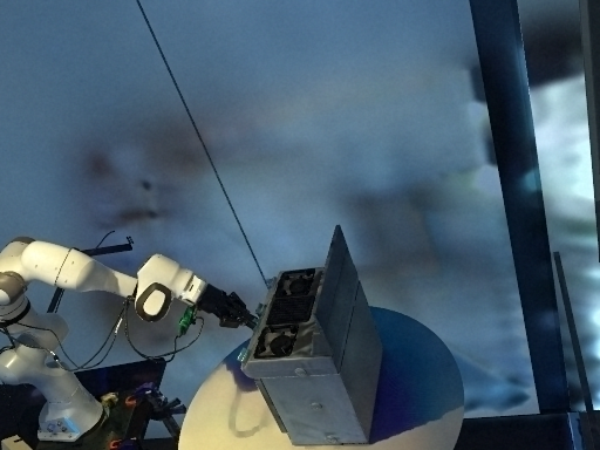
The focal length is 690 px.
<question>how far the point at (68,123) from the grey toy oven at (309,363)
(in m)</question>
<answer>1.37 meters.</answer>
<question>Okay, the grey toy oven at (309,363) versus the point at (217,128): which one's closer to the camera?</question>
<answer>The grey toy oven at (309,363).</answer>
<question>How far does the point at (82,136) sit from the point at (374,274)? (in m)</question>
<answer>1.24 meters.</answer>
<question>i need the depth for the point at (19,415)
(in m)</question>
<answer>2.49 meters.</answer>
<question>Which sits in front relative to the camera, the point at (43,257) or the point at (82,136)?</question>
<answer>The point at (43,257).</answer>
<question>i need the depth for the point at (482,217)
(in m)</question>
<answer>2.51 meters.</answer>
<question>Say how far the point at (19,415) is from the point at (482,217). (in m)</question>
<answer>1.82 meters.</answer>
